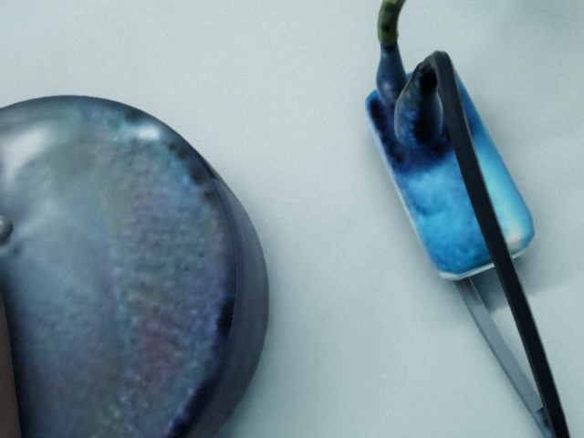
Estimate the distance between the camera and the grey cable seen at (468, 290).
18.5cm

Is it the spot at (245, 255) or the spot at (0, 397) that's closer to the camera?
the spot at (0, 397)

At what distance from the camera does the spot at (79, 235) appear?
17.2cm

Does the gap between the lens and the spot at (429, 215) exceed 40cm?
no

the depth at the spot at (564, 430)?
14.8cm

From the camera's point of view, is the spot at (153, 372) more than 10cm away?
yes

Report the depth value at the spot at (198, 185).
17.0cm

